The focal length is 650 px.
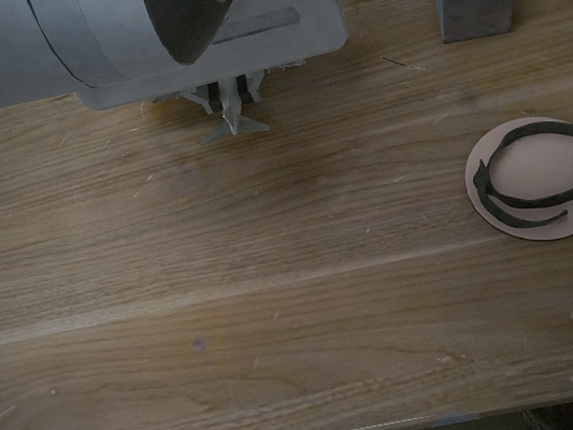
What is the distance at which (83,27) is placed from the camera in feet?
0.852

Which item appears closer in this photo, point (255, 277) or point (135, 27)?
point (135, 27)

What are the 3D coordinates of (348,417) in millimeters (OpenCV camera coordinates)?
(40, 129, 413)

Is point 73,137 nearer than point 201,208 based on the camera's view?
No

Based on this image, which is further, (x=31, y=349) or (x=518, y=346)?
(x=31, y=349)

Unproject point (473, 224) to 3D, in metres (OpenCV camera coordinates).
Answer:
(0.130, 0.006, 0.451)

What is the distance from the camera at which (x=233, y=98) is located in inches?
19.93

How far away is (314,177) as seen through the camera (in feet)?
1.626

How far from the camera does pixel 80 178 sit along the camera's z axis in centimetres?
54.6

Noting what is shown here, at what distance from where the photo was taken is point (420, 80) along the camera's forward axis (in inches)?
20.19

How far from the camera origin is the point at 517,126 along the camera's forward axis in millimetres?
472

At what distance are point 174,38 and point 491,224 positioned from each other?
0.879ft

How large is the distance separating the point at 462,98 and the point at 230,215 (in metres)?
0.200

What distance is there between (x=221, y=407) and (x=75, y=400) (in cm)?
10.9

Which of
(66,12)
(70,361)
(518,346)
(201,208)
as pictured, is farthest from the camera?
(201,208)

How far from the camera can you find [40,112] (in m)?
0.590

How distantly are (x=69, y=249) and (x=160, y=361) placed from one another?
12.7 centimetres

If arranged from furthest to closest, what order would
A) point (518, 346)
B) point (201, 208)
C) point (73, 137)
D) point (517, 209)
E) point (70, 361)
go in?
point (73, 137) → point (201, 208) → point (70, 361) → point (517, 209) → point (518, 346)

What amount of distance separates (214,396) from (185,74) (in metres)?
0.225

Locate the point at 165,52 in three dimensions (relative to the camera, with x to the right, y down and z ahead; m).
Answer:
(-0.051, -0.069, 0.274)

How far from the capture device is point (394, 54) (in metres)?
0.530

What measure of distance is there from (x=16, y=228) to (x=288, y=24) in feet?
0.930

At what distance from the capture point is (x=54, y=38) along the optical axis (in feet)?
0.864
